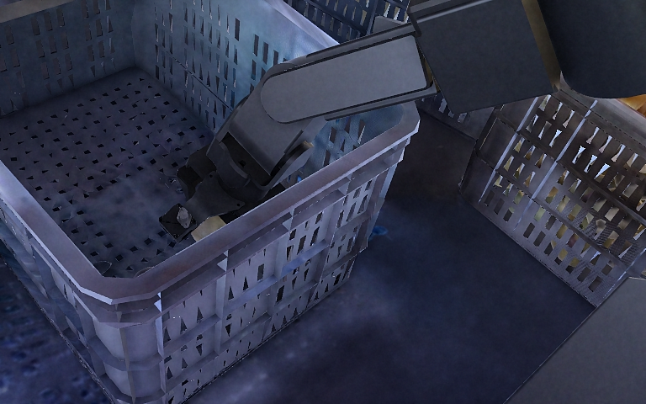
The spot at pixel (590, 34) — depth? 0.412 m
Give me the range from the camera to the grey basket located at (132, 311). 0.496 m
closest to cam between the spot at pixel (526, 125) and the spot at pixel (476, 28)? The spot at pixel (476, 28)
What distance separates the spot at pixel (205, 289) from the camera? 0.553 m
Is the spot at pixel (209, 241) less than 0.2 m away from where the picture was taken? No
